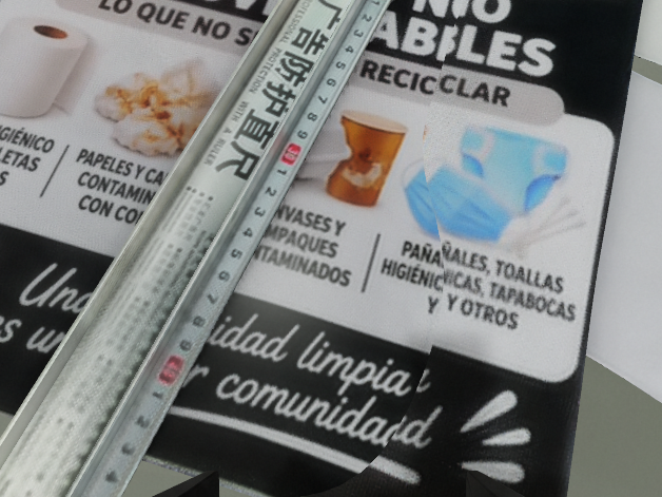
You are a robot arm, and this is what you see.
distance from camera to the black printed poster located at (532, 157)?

The depth is 169 millimeters.

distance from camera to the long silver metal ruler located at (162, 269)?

The depth is 167 millimeters.

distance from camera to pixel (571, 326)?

The depth is 151 millimeters.

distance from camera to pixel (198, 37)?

The depth is 194 millimeters.

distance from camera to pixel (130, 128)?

The depth is 185 millimeters.

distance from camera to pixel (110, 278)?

The depth is 160 millimeters.

